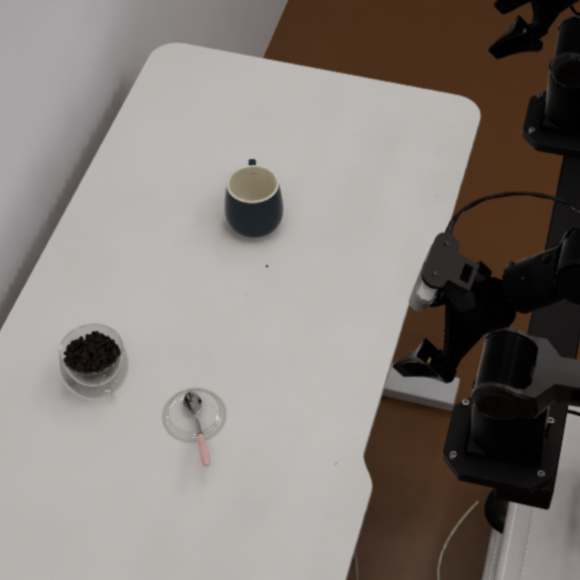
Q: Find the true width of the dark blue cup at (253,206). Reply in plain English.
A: To fit around the dark blue cup at (253,206), the fingers should spread 9 cm.
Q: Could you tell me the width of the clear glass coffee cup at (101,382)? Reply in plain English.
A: The clear glass coffee cup at (101,382) is approximately 10 cm in width.
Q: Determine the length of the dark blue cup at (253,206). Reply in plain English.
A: Tip to tip, the dark blue cup at (253,206) measures about 13 cm.
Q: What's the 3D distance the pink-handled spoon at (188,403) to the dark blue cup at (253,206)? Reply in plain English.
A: Taking depth into account, the pink-handled spoon at (188,403) and the dark blue cup at (253,206) are 33 cm apart.
